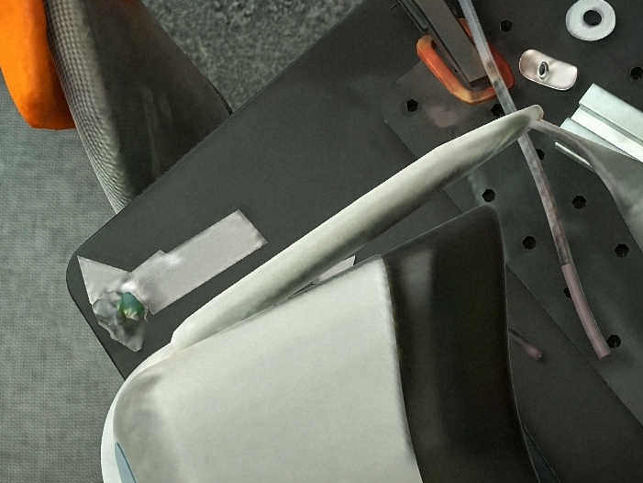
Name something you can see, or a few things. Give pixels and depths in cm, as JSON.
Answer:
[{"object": "white washer", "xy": [591, 3], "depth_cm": 42.7}]

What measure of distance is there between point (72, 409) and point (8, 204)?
17.6 centimetres

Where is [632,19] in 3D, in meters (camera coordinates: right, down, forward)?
(0.125, -0.089, 0.425)

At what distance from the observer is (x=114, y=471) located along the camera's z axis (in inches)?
12.58

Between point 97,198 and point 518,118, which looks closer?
point 518,118

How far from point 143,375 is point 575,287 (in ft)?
0.657

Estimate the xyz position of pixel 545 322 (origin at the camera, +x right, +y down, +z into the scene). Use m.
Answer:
(0.091, 0.033, 0.428)

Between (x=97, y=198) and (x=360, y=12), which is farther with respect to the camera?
(x=97, y=198)

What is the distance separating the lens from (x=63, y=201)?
833mm

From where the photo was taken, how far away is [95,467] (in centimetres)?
78.3

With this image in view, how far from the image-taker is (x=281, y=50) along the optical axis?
131.6 cm

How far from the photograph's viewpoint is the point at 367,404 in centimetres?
23.0

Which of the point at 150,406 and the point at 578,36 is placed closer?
the point at 150,406

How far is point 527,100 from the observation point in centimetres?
43.0

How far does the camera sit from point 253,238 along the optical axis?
1.517 feet

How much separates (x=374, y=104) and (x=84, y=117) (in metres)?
0.144

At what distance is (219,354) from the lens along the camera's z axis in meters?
0.241

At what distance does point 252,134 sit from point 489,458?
0.876ft
